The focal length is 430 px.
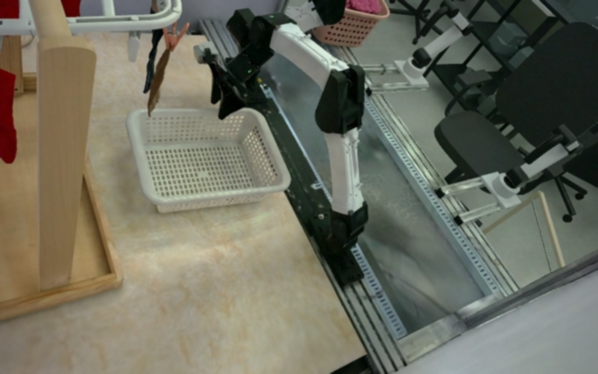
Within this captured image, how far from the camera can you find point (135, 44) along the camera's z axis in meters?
0.583

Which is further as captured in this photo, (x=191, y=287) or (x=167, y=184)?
(x=167, y=184)

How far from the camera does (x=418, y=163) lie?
145.7cm

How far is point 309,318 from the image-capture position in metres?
0.969

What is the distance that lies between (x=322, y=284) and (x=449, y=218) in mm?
549

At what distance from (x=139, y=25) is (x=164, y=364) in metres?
0.598

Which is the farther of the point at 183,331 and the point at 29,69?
the point at 29,69

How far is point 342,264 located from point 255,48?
55.9 centimetres

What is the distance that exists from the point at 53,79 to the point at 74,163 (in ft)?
0.445

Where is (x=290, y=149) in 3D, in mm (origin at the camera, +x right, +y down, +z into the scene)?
(-24, -111, 1256)

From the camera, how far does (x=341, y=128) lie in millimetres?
883

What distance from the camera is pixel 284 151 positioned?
1.241 meters

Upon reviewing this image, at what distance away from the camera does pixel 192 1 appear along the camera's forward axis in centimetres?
138.9

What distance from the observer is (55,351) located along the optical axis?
0.749m

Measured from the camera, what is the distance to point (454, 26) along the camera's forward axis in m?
1.614

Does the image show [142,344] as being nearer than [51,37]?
No

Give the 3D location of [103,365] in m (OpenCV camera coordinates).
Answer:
(-0.351, 0.320, 0.764)
